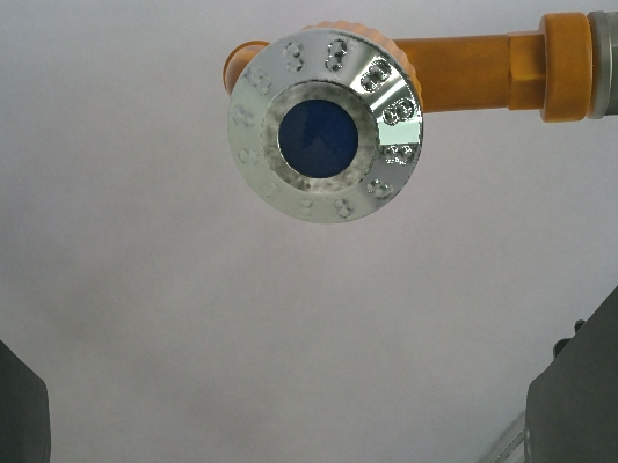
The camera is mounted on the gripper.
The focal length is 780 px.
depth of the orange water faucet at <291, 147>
14.8 centimetres

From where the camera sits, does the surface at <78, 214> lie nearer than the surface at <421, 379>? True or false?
True

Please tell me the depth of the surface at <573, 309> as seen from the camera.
76.7 centimetres

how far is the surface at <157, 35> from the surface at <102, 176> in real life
9.7 centimetres

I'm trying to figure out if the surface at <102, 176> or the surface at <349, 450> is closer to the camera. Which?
The surface at <102, 176>

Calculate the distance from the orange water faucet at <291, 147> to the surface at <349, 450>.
60.0 centimetres

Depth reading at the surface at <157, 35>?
48.6 centimetres

